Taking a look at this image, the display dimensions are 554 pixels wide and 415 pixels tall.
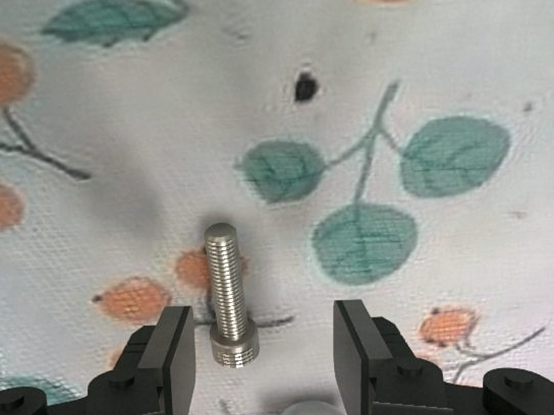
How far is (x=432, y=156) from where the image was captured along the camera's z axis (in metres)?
0.171

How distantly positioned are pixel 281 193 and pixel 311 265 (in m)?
0.031

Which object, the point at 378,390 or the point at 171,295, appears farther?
the point at 171,295

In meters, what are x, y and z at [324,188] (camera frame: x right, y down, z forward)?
(0.014, -0.006, 0.175)

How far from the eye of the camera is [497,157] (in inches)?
6.82

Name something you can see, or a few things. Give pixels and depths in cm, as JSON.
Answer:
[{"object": "silver bolt", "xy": [233, 333], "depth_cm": 18.9}]

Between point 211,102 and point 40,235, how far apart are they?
6.7cm

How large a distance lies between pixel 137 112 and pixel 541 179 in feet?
0.395

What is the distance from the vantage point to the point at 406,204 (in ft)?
0.593

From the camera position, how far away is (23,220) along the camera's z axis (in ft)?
0.563

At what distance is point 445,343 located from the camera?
220 millimetres

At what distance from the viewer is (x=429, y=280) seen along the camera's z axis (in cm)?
20.1

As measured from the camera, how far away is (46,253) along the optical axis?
0.179 meters

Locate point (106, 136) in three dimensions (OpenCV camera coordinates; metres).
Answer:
(-0.046, -0.019, 0.158)

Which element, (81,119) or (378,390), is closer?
(378,390)

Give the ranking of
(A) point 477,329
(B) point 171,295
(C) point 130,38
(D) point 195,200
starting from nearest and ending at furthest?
(C) point 130,38, (D) point 195,200, (B) point 171,295, (A) point 477,329

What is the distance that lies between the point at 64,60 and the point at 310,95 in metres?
0.062

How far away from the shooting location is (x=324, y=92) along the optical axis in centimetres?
15.6
